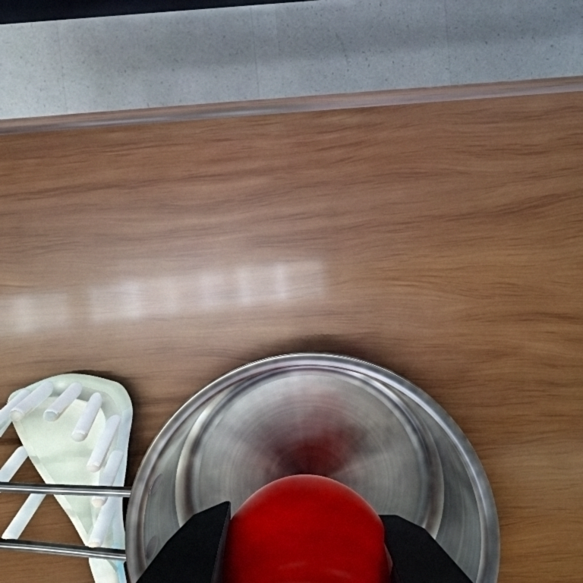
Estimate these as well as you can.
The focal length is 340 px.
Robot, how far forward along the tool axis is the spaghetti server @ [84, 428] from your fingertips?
6 mm
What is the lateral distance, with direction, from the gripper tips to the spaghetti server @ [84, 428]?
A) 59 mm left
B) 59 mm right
A
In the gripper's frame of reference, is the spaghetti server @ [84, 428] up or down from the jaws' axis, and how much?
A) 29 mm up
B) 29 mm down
A
